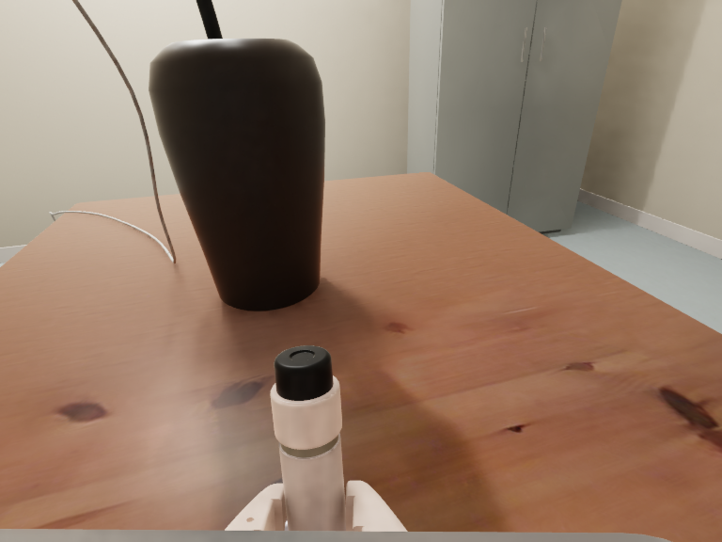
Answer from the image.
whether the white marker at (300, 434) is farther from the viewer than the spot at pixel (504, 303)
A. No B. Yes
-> A
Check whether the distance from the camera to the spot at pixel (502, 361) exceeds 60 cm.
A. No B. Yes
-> A
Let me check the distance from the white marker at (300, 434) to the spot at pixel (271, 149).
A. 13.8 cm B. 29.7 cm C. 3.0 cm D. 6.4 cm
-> B
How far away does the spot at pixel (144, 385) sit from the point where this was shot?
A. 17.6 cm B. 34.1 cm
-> B
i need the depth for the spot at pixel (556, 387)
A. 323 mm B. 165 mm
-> A
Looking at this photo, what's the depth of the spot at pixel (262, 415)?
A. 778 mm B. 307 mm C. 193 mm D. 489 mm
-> B
